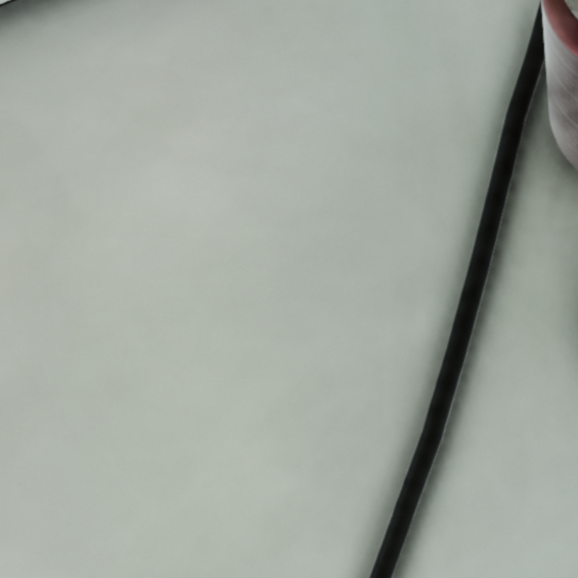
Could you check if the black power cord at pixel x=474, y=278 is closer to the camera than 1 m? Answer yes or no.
no
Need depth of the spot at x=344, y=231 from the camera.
1.76 m
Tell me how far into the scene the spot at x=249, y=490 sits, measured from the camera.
1.72 m
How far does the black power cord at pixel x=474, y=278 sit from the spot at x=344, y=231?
0.05 m
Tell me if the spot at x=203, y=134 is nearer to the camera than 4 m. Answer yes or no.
yes
